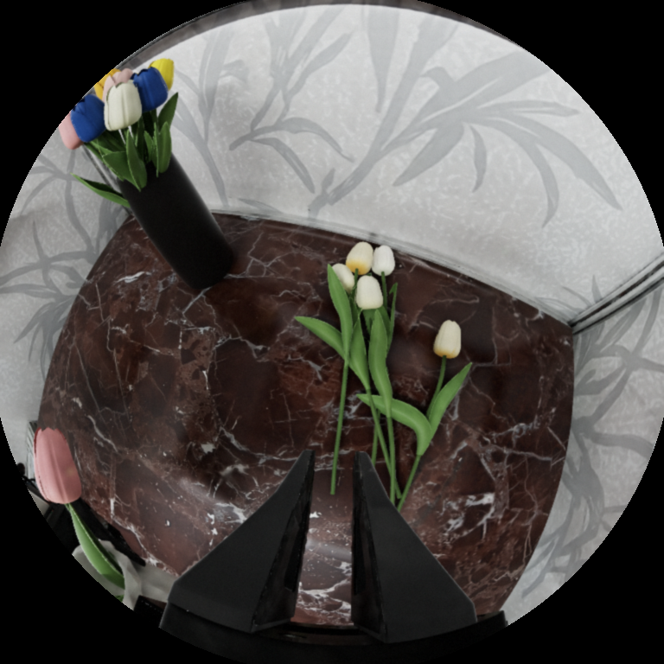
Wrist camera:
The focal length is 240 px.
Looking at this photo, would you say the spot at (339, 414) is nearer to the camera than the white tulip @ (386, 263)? yes
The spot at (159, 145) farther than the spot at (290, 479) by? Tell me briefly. Just about 57 mm.
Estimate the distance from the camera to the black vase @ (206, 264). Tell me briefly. Estimated at 285 mm.
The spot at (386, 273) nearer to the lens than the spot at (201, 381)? no
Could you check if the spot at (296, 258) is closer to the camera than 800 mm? yes
